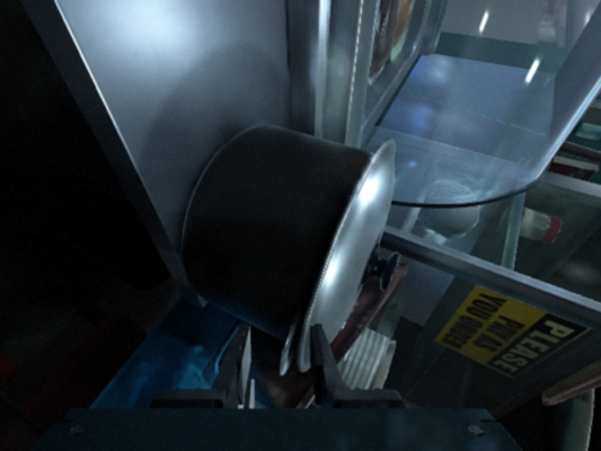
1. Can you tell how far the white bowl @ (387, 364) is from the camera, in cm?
77.8 cm
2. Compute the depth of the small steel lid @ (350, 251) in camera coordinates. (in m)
0.353 m
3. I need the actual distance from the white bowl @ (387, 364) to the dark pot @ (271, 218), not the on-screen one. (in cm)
57.3 cm
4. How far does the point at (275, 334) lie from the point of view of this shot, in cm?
42.9 cm
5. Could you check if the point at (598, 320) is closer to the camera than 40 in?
yes
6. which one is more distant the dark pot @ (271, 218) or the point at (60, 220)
the point at (60, 220)
